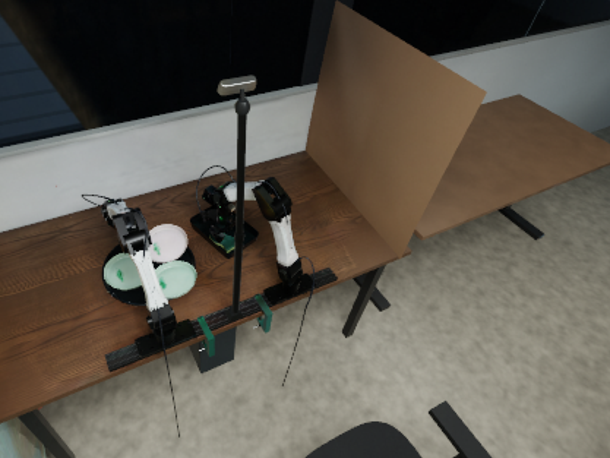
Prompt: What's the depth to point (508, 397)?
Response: 2.32 m

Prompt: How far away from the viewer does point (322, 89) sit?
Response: 1.99 m

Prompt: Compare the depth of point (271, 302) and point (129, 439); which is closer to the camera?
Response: point (271, 302)

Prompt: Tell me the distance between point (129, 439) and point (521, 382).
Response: 2.01 m

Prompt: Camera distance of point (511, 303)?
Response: 2.76 m

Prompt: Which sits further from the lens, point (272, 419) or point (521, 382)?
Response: point (521, 382)

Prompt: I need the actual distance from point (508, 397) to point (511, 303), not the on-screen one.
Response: 0.63 m

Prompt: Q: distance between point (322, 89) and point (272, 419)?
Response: 1.59 m

